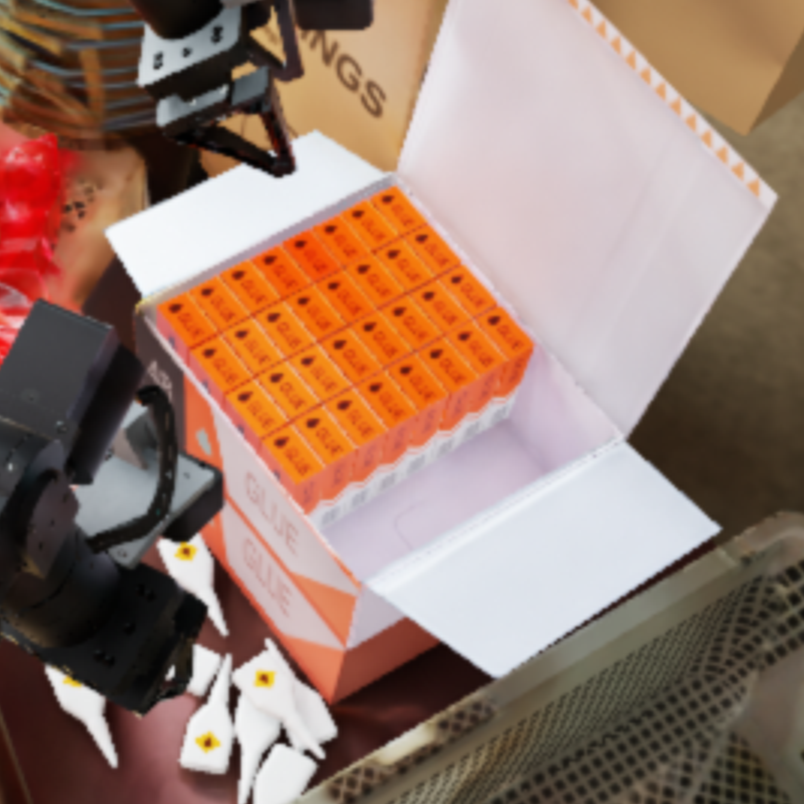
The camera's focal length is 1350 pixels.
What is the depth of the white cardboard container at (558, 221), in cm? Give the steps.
True size ~ 36.2 cm
Edges: (249, 526), (701, 118)
Size in the image = sqrt((701 - 249)**2 + (526 - 118)**2) = 609 px
Depth = focal length * true size / size in the image = 1350 * 36.2 / 609 = 80.2 cm
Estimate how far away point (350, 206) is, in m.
0.93
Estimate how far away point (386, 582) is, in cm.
80.4
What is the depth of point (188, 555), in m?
1.02
